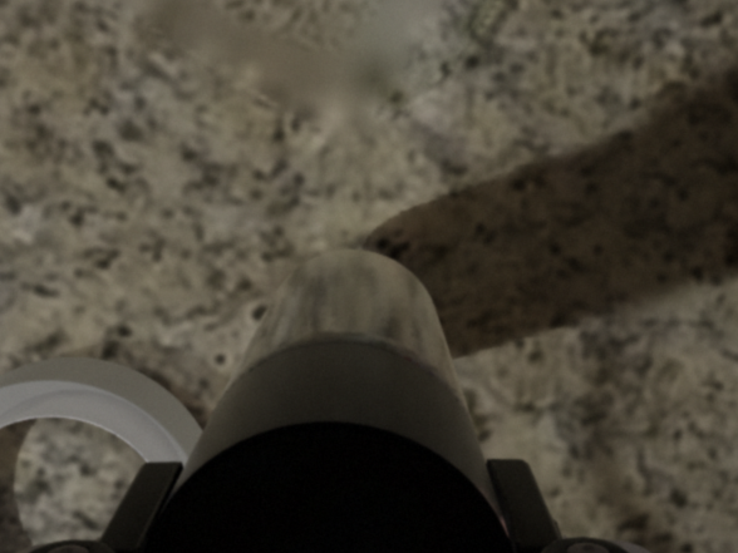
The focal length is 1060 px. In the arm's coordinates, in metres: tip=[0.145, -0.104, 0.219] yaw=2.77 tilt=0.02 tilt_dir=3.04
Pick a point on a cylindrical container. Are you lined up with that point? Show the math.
Cylindrical container: at (300, 306)
Spot straight below the gripper: (340, 348)
Error right in the image ≈ -0.008 m
Error up in the image ≈ 0.026 m
Image right, in the arm's axes = (cos(yaw), sin(yaw)) = (cos(2.77), sin(2.77)) = (-0.932, 0.363)
Image up, in the arm's axes = (-sin(yaw), cos(yaw)) = (-0.363, -0.932)
Move = error right × image right + error up × image up = -0.008 × (-0.932, 0.363) + 0.026 × (-0.363, -0.932) = (-0.002, -0.027) m
Goal = tip + move = (0.145, -0.104) + (-0.002, -0.027) = (0.143, -0.131) m
Distance to move = √((-0.002)² + (-0.027)²) = 0.027 m
Lined up (within 0.02 m)? 0.027 ≥ 0.02, so no
